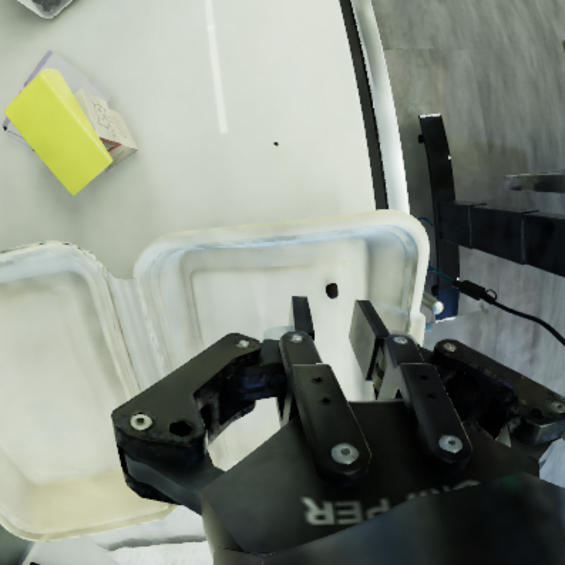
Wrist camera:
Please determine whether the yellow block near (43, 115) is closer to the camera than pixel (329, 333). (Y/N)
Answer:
Y
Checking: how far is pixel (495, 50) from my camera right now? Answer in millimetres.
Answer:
The range from the camera to pixel (495, 50) is 940 mm.
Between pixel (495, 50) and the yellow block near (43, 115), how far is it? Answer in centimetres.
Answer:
Straight-line distance, the yellow block near (43, 115) to pixel (495, 50): 141.1 cm.
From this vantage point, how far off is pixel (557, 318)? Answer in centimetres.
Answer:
Pixel (557, 318) lies at roughly 120.0 cm from the camera.
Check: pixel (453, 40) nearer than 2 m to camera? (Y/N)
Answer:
Y
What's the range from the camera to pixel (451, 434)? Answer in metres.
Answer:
The range from the camera to pixel (451, 434) is 0.076 m.
